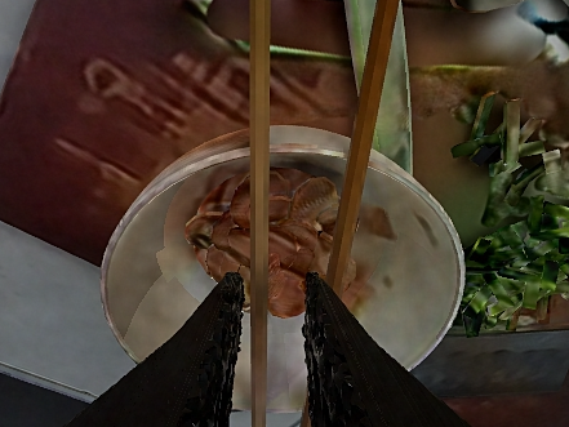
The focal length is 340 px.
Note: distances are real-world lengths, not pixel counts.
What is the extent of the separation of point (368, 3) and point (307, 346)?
118 millimetres

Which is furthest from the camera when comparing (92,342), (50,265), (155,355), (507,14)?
(92,342)

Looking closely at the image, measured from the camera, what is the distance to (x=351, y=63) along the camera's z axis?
0.502 feet

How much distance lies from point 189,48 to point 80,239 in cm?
12.3

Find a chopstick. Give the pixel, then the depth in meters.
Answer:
(256, 61), 0.085 meters

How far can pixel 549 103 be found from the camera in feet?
0.562

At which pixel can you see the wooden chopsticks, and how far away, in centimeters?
[370,88], 9.1 centimeters

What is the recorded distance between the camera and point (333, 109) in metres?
0.162

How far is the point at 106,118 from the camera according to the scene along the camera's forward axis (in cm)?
15.3

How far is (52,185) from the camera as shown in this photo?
0.167 m

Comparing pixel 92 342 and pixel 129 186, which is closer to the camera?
pixel 129 186

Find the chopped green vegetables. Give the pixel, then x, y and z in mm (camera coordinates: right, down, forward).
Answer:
[494,276], at (113, 35, 200)

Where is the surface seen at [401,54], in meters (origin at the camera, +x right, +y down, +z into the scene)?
(0.043, -0.061, 0.137)

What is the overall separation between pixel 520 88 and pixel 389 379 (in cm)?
16.5

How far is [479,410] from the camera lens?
30.7 cm

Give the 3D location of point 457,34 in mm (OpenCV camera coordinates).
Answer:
(71, -75, 152)

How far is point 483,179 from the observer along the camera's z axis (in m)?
0.189

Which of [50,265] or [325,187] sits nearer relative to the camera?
[325,187]

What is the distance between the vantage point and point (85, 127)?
154mm

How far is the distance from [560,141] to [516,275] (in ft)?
0.232
